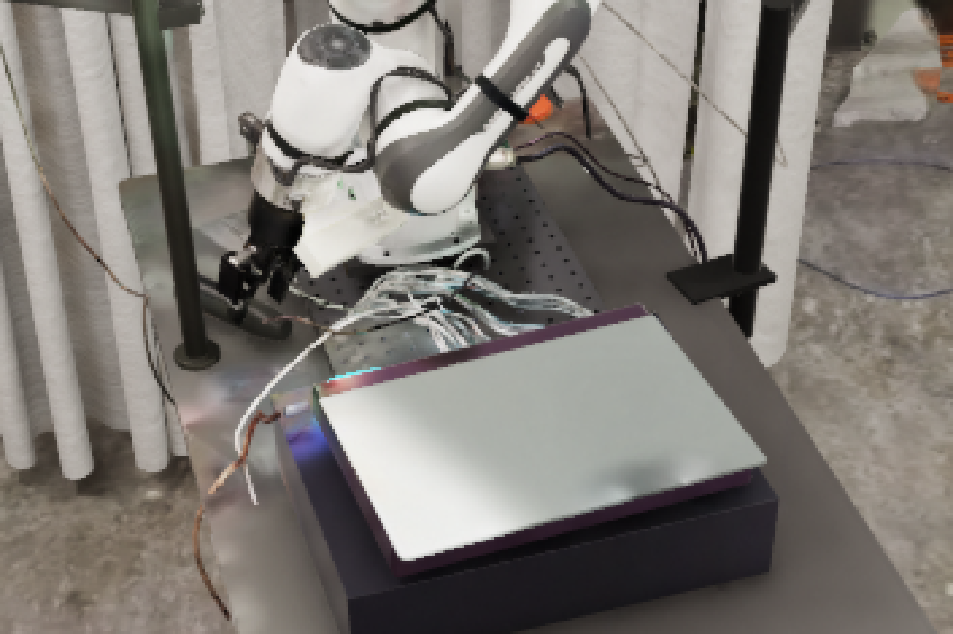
the laptop at pixel x=411, y=438 z distance from camera (m) ... 1.73
